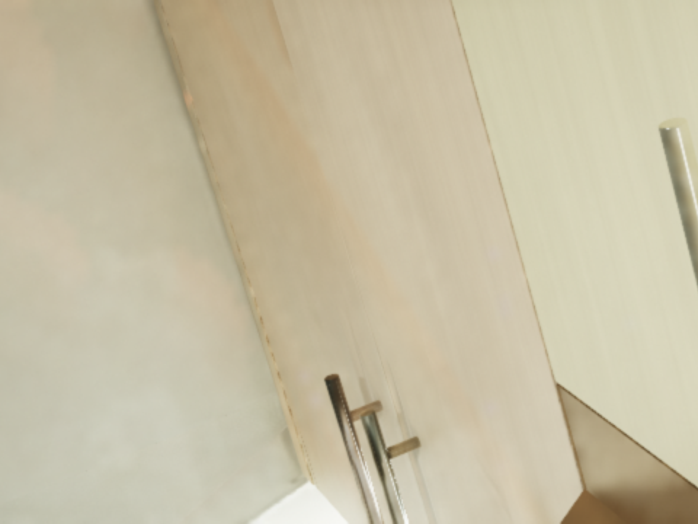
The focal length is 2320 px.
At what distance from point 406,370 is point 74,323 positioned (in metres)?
0.548

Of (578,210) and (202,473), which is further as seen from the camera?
(202,473)

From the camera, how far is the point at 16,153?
2.071 meters

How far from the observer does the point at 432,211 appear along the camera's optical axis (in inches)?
56.71

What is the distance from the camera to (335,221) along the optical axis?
5.619ft

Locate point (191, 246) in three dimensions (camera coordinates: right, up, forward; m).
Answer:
(-0.145, 0.014, 2.145)

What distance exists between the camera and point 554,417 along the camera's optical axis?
4.430 ft

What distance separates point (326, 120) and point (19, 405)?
63.3 centimetres

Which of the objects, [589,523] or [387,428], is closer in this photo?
[589,523]

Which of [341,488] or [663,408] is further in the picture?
[341,488]

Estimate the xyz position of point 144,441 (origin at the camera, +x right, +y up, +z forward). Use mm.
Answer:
(-191, -168, 2181)

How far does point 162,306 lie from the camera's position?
2151 millimetres

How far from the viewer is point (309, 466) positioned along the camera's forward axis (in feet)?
7.212

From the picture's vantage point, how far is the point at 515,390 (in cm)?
141.0

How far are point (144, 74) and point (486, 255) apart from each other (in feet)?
2.593

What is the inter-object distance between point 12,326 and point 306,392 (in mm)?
276

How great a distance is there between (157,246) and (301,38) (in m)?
0.572

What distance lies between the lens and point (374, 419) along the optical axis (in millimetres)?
1691

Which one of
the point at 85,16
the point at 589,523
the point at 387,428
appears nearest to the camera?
the point at 589,523

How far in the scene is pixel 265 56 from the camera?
68.14 inches

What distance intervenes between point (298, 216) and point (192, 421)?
42.2 cm

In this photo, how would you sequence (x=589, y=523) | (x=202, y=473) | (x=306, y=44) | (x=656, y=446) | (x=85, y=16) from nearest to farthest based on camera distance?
(x=656, y=446)
(x=589, y=523)
(x=306, y=44)
(x=85, y=16)
(x=202, y=473)

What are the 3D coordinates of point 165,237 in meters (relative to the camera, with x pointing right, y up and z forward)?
(-0.169, 0.022, 2.135)
